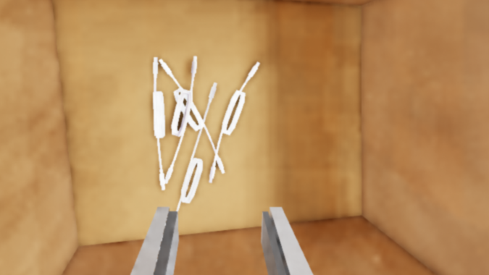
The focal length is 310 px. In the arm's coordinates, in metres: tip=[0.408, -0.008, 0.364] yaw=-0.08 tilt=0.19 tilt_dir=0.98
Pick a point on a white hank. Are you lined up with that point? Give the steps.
White hank: at (193, 163)
Spot straight below the gripper: (192, 107)
Gap right in the picture ≈ 0.002 m
Gap up in the picture ≈ -0.091 m
Picture right, in the arm's axes = (cos(yaw), sin(yaw)) = (cos(-0.08), sin(-0.08)) = (0.997, -0.080)
Picture up, in the arm's axes = (-sin(yaw), cos(yaw)) = (0.080, 0.997)
Move = gap right × picture right + gap up × picture up = 0.002 × (0.997, -0.080) + (-0.091) × (0.080, 0.997) = (-0.005, -0.091) m
New position = tip + move = (0.408, -0.008) + (-0.005, -0.091) = (0.403, -0.099) m
Distance to move = √((-0.005)² + (-0.091)²) = 0.091 m
Lined up (within 0.02 m)? 0.091 ≥ 0.02, so no
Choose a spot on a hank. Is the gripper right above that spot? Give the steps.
Hank: at (180, 103)
Spot straight below the gripper: (192, 107)
Gap right in the picture ≈ -0.018 m
Gap up in the picture ≈ 0.008 m
Picture right, in the arm's axes = (cos(yaw), sin(yaw)) = (cos(-0.08), sin(-0.08)) = (0.997, -0.080)
Picture up, in the arm's axes = (-sin(yaw), cos(yaw)) = (0.080, 0.997)
Move = gap right × picture right + gap up × picture up = -0.018 × (0.997, -0.080) + 0.008 × (0.080, 0.997) = (-0.017, 0.009) m
New position = tip + move = (0.408, -0.008) + (-0.017, 0.009) = (0.391, 0.001) m
Distance to move = √((-0.017)² + 0.009²) = 0.019 m
Lined up (within 0.02 m)? 0.019 < 0.02, so yes
